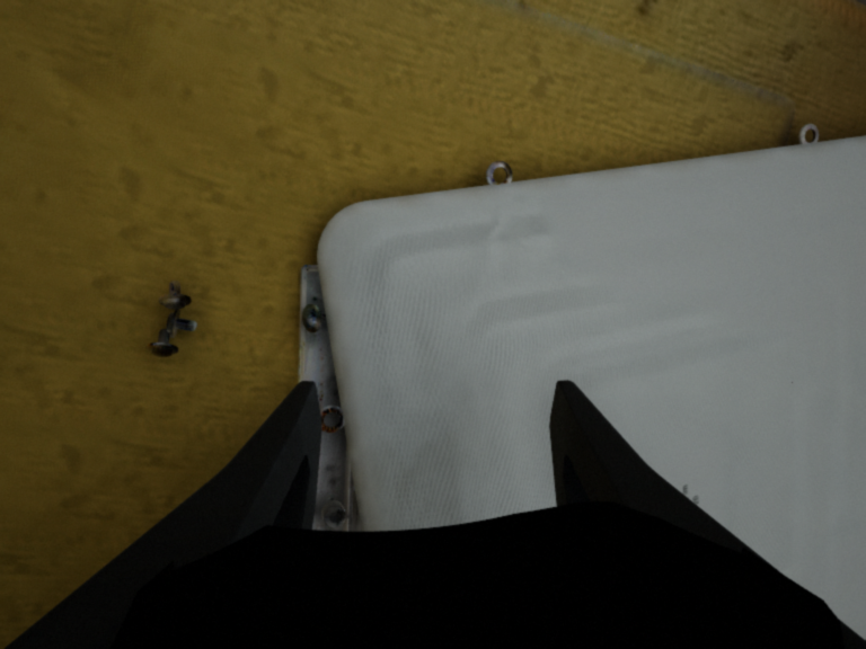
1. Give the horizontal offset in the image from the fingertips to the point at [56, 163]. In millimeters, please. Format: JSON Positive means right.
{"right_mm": -79}
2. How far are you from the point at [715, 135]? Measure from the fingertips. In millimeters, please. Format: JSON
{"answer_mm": 117}
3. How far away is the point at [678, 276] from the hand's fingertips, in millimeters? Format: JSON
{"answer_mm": 84}
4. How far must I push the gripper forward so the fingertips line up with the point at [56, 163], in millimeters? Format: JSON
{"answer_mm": 31}
